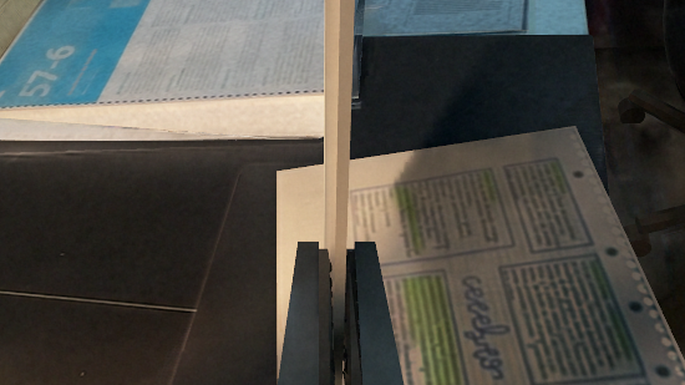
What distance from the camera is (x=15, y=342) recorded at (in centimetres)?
43.0

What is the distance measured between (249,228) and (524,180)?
183mm

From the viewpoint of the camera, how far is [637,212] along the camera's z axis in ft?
4.657

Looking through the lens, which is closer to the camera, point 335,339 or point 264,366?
point 335,339

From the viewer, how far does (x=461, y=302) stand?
15.82 inches

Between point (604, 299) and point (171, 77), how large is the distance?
34.6 centimetres

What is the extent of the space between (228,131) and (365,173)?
115mm

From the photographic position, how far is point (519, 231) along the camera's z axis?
431 millimetres

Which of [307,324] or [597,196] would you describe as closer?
[307,324]

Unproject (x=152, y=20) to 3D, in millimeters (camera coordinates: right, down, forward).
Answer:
(-164, -149, 606)

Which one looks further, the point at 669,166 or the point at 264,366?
the point at 669,166

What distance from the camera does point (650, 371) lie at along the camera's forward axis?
1.174ft

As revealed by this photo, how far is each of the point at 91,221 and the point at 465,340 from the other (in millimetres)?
275

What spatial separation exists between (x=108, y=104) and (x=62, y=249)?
118 millimetres

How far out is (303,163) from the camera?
50.5cm

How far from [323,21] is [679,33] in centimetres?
83.1

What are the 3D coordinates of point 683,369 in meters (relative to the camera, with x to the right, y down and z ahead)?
(0.169, 0.088, 0.356)

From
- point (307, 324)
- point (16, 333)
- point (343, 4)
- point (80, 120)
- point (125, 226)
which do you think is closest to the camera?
point (343, 4)

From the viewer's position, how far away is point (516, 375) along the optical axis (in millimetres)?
366

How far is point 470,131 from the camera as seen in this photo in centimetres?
50.3

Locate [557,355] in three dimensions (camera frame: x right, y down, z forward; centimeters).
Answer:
(11.2, 8.5, 37.1)

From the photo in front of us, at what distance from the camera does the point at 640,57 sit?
1.750m

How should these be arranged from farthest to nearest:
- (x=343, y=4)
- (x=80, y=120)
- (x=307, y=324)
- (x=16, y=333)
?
1. (x=80, y=120)
2. (x=16, y=333)
3. (x=307, y=324)
4. (x=343, y=4)
